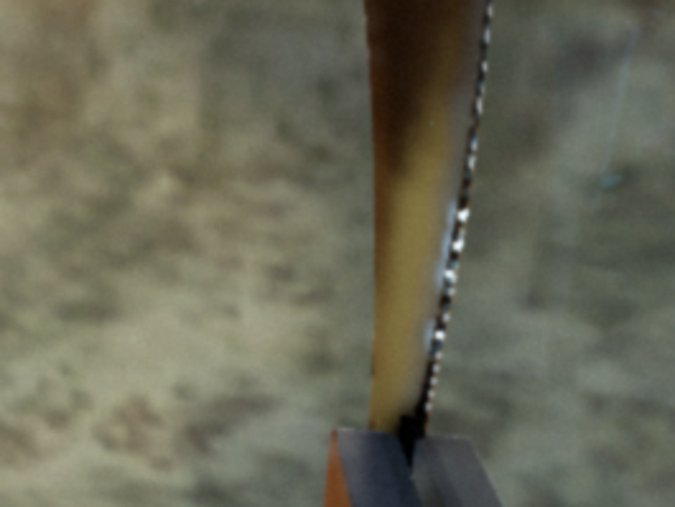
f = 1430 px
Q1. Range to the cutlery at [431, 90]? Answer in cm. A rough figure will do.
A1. 15 cm

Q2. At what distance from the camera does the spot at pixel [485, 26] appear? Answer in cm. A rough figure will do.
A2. 15 cm

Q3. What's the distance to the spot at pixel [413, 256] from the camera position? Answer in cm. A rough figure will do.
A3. 16 cm

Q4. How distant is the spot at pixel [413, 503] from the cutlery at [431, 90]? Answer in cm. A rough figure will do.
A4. 4 cm

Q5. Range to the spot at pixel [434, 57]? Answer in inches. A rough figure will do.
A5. 6 in

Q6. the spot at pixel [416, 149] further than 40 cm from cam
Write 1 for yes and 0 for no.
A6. 0

